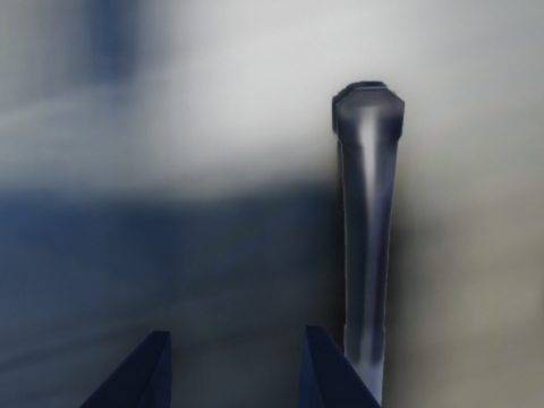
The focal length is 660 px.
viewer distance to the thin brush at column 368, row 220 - 11 centimetres
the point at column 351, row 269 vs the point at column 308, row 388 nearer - the point at column 308, row 388
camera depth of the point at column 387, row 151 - 11 centimetres
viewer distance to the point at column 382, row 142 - 11 centimetres
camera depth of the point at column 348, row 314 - 12 centimetres
